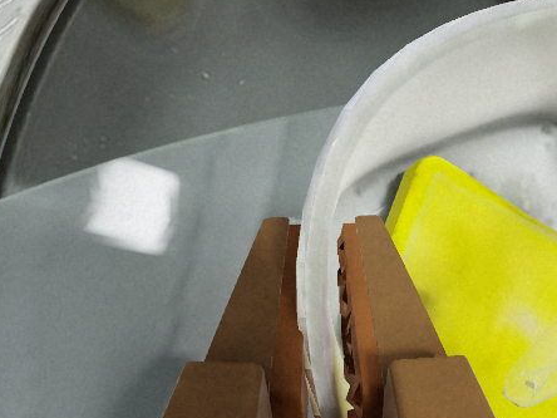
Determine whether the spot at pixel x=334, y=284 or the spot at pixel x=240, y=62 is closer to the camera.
the spot at pixel x=334, y=284
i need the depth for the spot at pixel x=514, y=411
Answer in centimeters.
around 9.4 cm
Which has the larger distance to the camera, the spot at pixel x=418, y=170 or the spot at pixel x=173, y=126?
the spot at pixel x=173, y=126
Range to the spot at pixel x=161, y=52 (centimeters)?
around 26.2 cm
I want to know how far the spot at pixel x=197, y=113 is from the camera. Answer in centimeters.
around 28.9 cm
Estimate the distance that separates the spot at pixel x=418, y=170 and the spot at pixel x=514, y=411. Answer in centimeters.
around 8.0 cm
